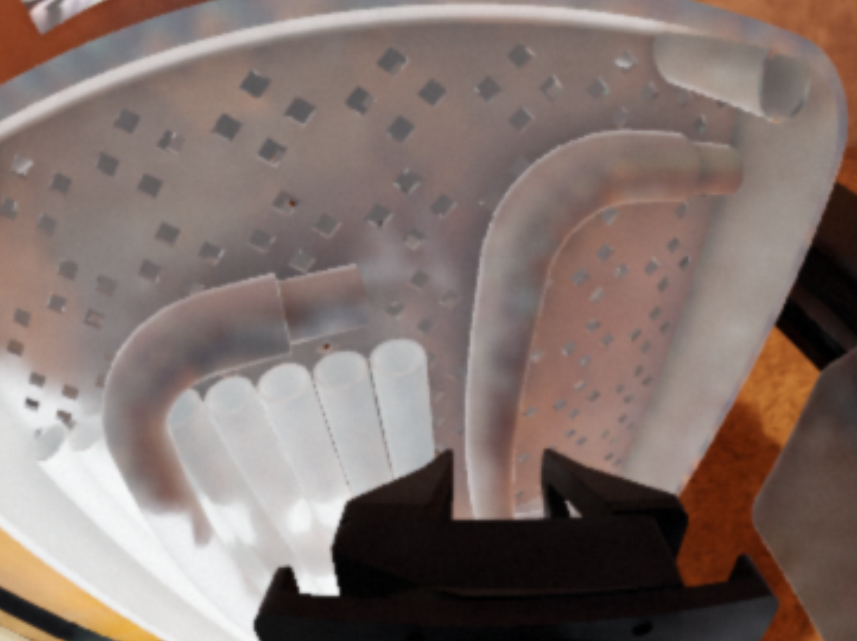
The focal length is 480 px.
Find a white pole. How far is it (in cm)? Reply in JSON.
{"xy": [407, 411], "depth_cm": 15.3}
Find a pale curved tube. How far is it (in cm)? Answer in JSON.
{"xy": [554, 202], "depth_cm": 11.4}
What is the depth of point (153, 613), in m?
0.173
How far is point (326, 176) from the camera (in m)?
0.110
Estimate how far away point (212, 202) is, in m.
0.103
